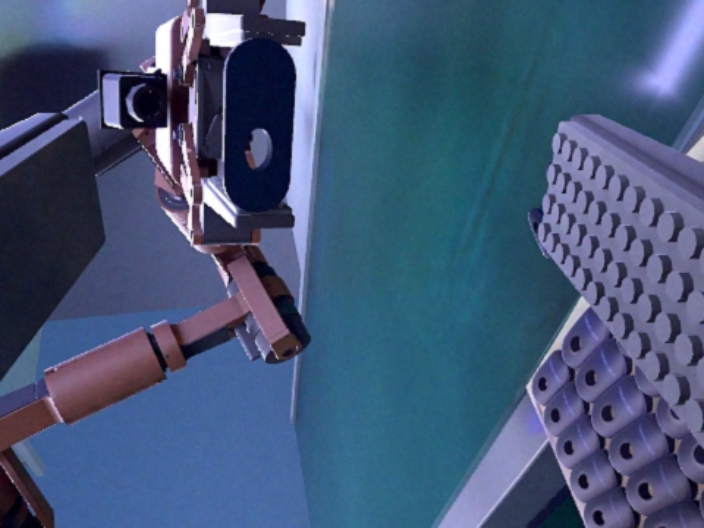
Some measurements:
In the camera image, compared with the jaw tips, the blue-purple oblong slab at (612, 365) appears lower.
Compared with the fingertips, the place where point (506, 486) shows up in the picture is lower.
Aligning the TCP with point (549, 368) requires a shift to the right.
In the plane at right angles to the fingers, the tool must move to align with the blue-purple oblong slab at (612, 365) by 166mm to the right and 175mm down.
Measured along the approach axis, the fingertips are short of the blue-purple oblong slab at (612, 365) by 185mm.
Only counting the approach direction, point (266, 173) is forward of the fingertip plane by 99mm.
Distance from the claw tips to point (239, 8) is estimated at 177mm.
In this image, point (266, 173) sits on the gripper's left.
